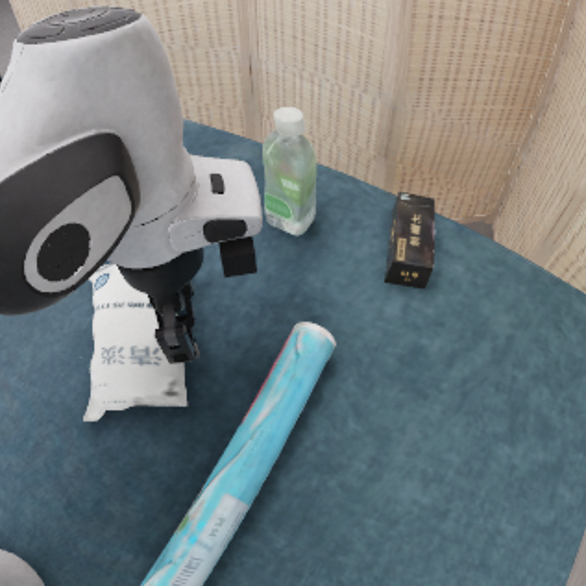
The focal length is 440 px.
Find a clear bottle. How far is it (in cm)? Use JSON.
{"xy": [293, 209], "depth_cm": 50.0}
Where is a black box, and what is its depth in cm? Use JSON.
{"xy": [420, 217], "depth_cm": 49.1}
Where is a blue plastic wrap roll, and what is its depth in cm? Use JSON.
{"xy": [178, 562], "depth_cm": 32.9}
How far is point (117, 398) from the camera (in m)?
0.427
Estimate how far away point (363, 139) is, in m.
1.151
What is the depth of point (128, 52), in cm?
18.8
